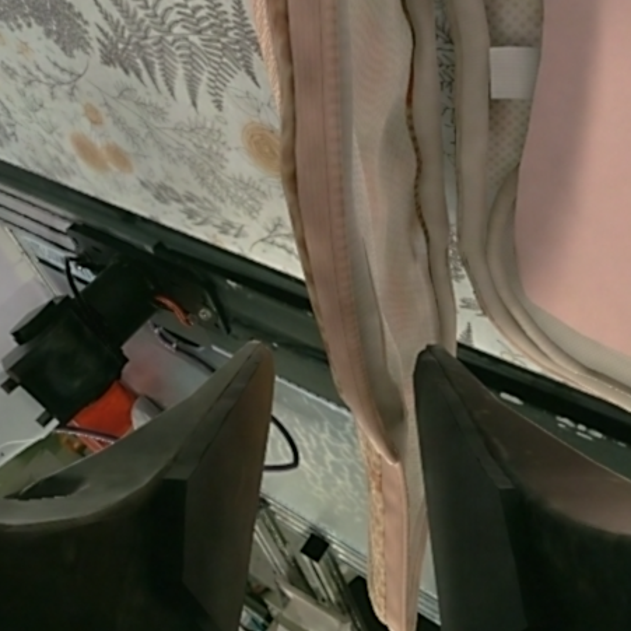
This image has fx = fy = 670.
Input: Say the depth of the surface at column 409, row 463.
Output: It's about 293 millimetres away.
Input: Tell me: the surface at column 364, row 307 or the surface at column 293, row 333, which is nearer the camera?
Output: Going with the surface at column 364, row 307.
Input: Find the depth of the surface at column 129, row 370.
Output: Approximately 935 millimetres.
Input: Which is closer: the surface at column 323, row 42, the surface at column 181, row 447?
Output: The surface at column 323, row 42 is closer to the camera.
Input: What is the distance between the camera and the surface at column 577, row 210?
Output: Maybe 255 millimetres.
